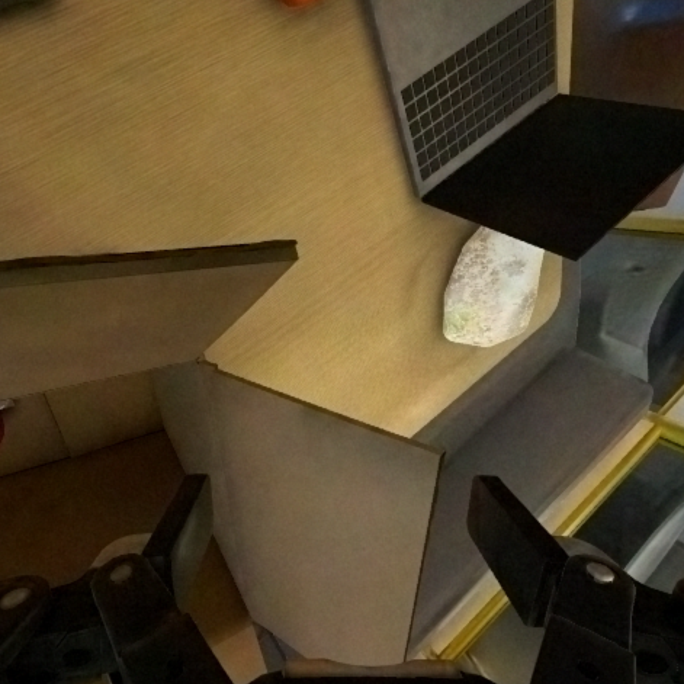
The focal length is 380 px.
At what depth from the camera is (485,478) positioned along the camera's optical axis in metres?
0.12

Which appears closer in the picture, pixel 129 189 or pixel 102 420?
pixel 129 189

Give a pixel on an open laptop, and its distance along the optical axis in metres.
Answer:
[491,22], 0.507 metres

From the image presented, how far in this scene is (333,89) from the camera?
0.43 m

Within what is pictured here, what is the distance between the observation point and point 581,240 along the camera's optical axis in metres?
0.43

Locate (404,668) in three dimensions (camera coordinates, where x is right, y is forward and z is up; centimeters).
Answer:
(1.0, 5.9, -5.5)

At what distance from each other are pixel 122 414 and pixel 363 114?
42.9cm

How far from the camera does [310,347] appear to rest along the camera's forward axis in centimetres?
51.8

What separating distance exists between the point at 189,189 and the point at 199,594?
35.5 centimetres

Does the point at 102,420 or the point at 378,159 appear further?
the point at 378,159

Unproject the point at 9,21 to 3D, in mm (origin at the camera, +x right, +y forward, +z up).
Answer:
(-238, 271, 225)

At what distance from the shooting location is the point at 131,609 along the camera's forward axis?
62mm

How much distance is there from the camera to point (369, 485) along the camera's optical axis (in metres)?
0.13

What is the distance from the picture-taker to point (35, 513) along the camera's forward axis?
0.30 meters

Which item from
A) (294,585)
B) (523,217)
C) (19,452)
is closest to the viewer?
(294,585)

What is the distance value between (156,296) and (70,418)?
39.0cm

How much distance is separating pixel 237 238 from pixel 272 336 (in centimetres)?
12.4

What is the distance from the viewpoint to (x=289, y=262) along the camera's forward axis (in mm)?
73
